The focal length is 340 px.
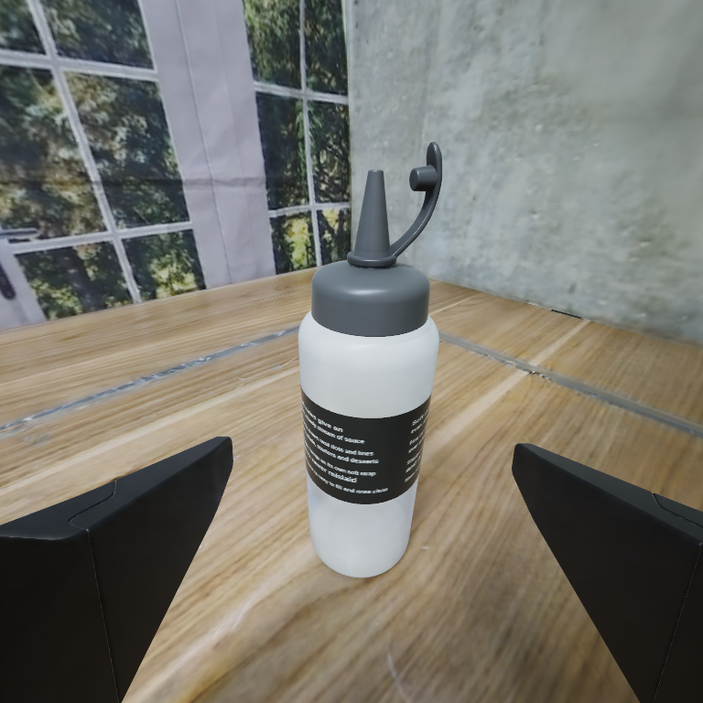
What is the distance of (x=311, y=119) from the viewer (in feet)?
2.263

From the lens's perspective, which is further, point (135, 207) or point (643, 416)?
point (135, 207)

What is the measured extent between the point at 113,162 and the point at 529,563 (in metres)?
0.653

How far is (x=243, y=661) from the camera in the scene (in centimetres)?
15.6

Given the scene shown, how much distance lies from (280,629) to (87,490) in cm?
16.7

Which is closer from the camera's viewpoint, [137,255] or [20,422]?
[20,422]

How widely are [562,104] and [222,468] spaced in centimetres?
63.1

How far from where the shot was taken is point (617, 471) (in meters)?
0.259

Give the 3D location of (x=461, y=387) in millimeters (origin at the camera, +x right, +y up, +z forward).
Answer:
(115, -38, 356)

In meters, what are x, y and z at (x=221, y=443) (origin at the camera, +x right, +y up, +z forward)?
(-0.037, -0.026, 0.097)

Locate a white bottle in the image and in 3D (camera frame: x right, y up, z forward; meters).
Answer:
[357, 373], at (0.002, -0.008, 0.124)

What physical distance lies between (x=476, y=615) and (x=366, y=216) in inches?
7.78

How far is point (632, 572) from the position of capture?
65 mm

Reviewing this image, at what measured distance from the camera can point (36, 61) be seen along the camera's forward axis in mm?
405

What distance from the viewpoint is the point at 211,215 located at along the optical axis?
604 millimetres

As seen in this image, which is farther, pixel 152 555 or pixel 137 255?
pixel 137 255

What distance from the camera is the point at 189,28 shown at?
49.6cm

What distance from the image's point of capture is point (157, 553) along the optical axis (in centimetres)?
7.0
